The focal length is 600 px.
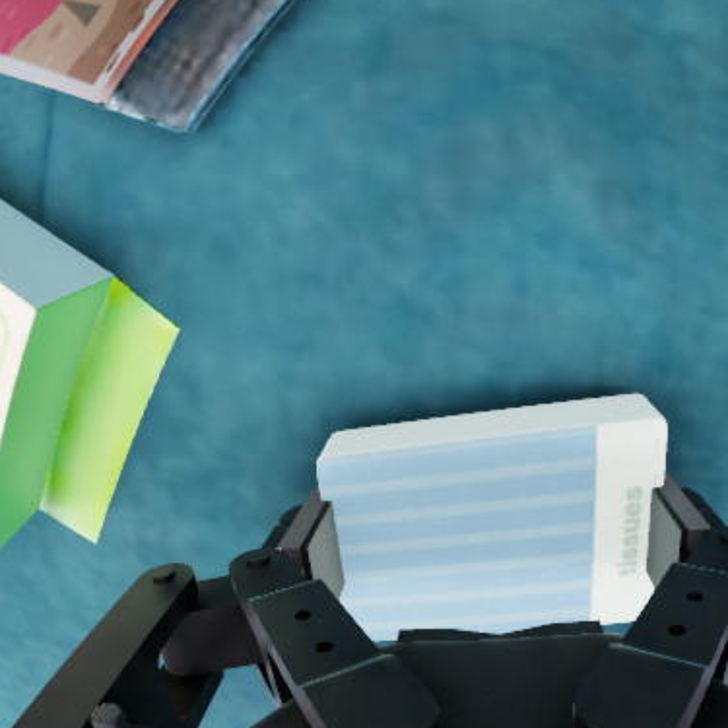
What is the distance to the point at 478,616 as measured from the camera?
0.137 m

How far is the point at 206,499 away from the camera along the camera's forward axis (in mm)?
171

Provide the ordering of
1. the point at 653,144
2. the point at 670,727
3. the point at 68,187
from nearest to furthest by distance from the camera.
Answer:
1. the point at 670,727
2. the point at 653,144
3. the point at 68,187

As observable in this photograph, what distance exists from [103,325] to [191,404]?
0.035 m

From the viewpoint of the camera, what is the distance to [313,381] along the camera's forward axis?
15.8cm

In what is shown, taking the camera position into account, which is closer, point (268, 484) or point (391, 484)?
point (391, 484)

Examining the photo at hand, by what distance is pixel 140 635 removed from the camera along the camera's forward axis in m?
0.087

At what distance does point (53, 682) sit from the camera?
0.076 m

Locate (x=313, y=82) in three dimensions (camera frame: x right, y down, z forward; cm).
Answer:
(-1.5, -7.2, 14.4)

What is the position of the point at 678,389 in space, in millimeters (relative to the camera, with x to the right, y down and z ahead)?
(81, 5, 141)

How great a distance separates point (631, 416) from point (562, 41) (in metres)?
0.094

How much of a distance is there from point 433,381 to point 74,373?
10.5cm

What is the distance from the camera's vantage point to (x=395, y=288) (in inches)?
5.90

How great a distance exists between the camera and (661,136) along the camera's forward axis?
0.429 feet

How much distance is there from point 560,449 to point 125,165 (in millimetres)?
137

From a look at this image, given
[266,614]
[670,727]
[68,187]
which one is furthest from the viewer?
[68,187]

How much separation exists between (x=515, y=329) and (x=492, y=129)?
0.165 ft

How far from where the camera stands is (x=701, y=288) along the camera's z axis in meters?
0.136

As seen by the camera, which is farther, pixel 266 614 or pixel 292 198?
pixel 292 198

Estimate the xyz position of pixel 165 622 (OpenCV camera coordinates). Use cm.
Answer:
(-3.6, 4.2, 9.4)

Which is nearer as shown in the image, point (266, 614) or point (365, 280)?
point (266, 614)

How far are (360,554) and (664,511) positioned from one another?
0.234 ft

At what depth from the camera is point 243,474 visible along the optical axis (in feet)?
0.547
